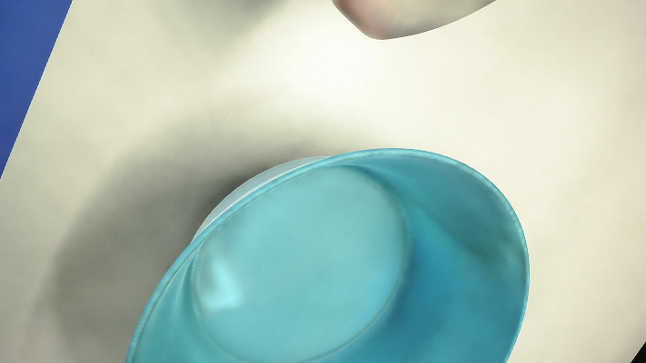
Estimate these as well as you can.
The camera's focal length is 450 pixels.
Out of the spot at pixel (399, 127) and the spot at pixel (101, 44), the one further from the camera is the spot at pixel (399, 127).
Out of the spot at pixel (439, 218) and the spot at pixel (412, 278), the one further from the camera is the spot at pixel (412, 278).
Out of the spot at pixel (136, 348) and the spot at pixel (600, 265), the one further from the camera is the spot at pixel (600, 265).
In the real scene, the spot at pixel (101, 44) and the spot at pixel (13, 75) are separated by 3.2cm, point to point.
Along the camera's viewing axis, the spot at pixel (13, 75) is 16.2cm out.
